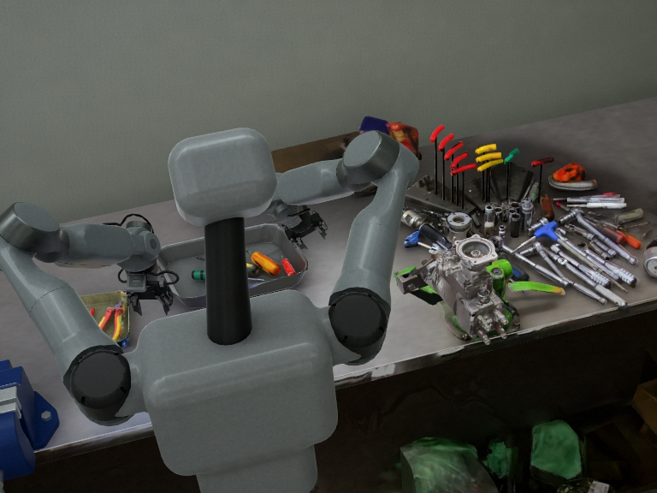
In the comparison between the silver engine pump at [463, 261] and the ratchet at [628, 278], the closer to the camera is the silver engine pump.
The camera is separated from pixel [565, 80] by 3.01 m.
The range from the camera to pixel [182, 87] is 2.68 m.
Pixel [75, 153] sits 2.71 m from the camera.
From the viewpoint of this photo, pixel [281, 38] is 2.67 m away.
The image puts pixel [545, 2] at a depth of 2.81 m.
